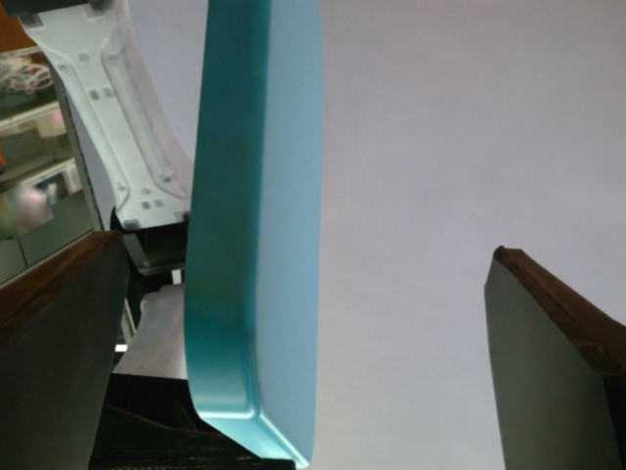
The spot at (619,69) sits 71 centimetres from the camera.
The depth offset of the blue box lid at pixel (281,131) relative to the spot at (533,318) is 6 centimetres.
Between the spot at (619,69) and the blue box lid at pixel (281,131), the distance is 61 centimetres.
The camera's distance to the spot at (594,382) comes out to 9 centimetres.
The estimated depth of the spot at (463,274) from the camera is 84 centimetres.
